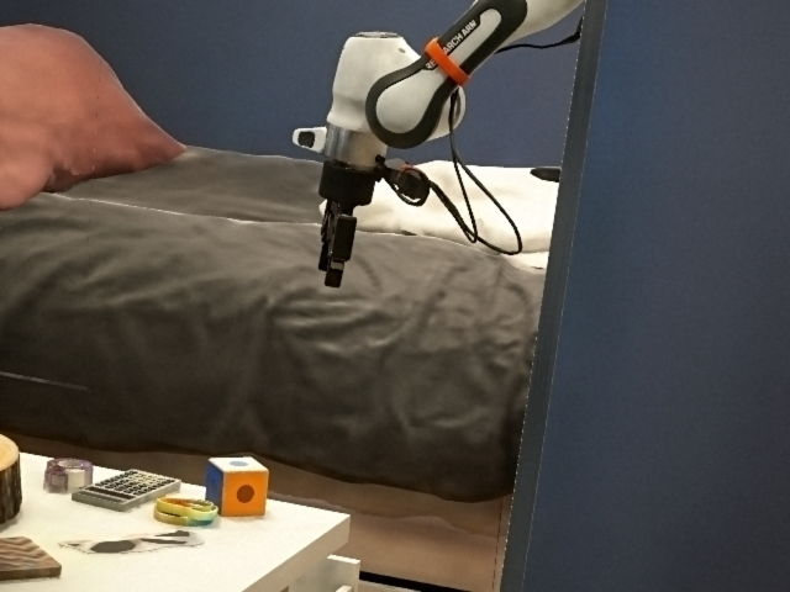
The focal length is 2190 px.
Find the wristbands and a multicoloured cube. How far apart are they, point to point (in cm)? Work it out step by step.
Wristbands: pixel (207, 513), depth ≈ 247.5 cm
Multicoloured cube: pixel (241, 490), depth ≈ 252.1 cm
Difference across the image ≈ 4.1 cm
Depth difference = 252.1 − 247.5 = 4.6 cm
Total distance = √(difference across the image² + depth difference²) = √(4.1² + 4.6²) = 6.2 cm
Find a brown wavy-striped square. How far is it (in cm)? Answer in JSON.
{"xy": [17, 558], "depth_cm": 227.0}
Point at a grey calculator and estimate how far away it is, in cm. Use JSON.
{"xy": [115, 491], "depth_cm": 254.8}
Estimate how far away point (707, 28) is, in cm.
197.2
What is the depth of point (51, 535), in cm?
239.4
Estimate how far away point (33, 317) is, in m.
3.992
